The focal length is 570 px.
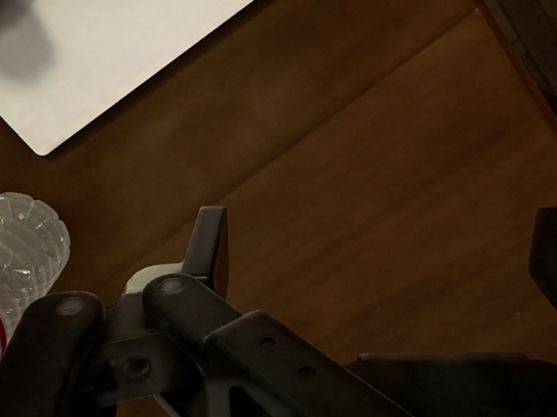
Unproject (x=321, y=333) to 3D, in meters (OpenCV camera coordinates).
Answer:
(0.029, 0.085, 0.393)

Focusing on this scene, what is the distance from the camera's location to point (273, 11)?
301mm

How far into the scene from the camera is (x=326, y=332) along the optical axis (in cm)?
39.3

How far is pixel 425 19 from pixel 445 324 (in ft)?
0.666

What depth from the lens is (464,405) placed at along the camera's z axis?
8.7 cm

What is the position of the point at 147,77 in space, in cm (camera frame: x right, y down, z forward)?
(-7.1, -7.1, 31.0)

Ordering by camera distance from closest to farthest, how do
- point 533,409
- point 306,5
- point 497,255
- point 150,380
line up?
1. point 533,409
2. point 150,380
3. point 306,5
4. point 497,255

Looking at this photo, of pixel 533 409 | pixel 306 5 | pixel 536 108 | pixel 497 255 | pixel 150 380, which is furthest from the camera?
pixel 497 255

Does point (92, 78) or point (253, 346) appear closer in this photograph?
point (253, 346)

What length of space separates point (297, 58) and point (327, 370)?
0.251 m

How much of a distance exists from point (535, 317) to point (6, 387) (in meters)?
0.370

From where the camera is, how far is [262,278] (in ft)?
1.228

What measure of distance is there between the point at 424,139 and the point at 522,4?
836 millimetres

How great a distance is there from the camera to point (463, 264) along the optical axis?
36.9cm

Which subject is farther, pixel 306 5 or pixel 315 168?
pixel 315 168

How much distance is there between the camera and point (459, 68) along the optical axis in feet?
1.027

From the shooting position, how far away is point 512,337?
0.394 meters

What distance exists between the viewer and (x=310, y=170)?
341mm

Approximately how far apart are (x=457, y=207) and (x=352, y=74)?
107mm

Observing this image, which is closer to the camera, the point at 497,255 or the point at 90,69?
the point at 90,69

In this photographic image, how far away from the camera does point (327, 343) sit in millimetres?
397

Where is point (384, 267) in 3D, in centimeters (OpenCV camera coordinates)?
(6.8, 3.8, 37.0)

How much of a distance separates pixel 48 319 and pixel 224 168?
0.241 m
